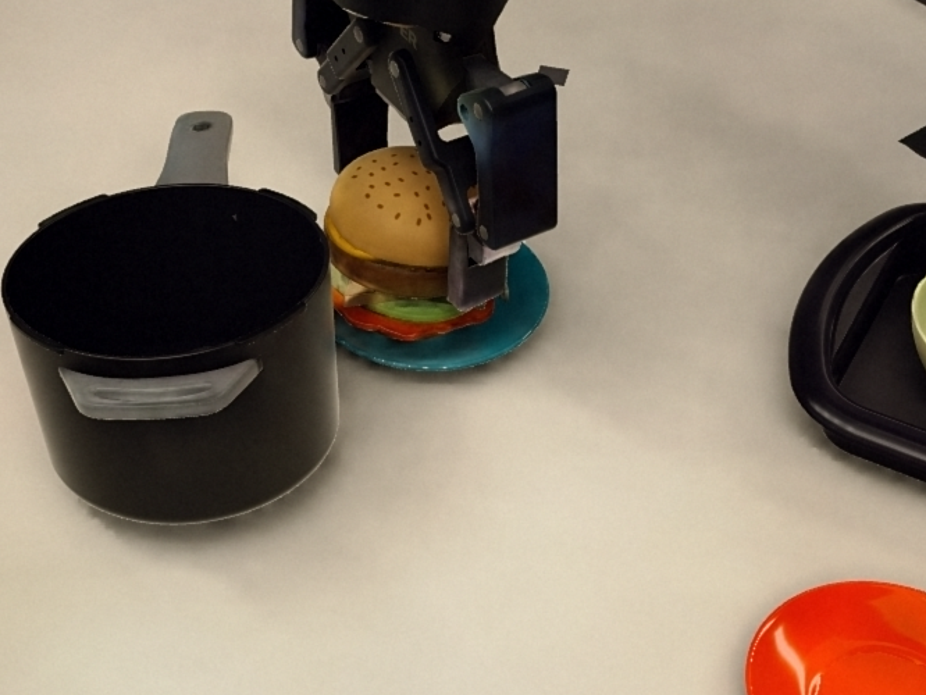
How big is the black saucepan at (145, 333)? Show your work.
Real span ≈ 10.8 cm
Endpoints: (23, 370), (330, 278)
Span in the image = sqrt((330 - 23)^2 + (370 - 278)^2) = 320 px
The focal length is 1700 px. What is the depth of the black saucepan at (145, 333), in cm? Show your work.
Depth = focal length * real span / span in the image = 1700 * 10.8 / 320 = 57.4 cm
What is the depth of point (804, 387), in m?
0.647
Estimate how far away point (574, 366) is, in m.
0.692
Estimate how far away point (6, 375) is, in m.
0.674
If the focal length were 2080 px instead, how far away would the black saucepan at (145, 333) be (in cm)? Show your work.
Depth = focal length * real span / span in the image = 2080 * 10.8 / 320 = 70.2 cm
